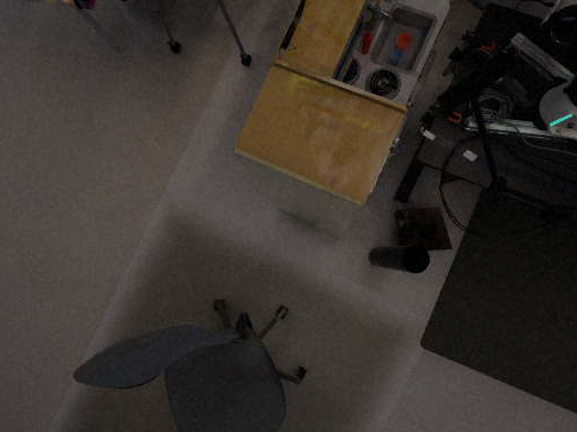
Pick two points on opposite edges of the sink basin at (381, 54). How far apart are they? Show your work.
True size ≈ 25.4 cm
Edge pixels: (390, 68), (416, 9)
Size in the image = sqrt((416 - 390)^2 + (68 - 9)^2) = 64 px
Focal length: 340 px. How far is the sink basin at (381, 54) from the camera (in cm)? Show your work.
Distance = focal length * true size / size in the image = 340 * 25.4 / 64 = 134.9 cm
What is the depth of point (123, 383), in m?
1.148
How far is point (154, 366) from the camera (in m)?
1.199
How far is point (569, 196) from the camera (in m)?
1.096
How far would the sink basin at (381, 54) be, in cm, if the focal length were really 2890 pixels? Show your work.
Distance = focal length * true size / size in the image = 2890 * 25.4 / 64 = 1147.0 cm
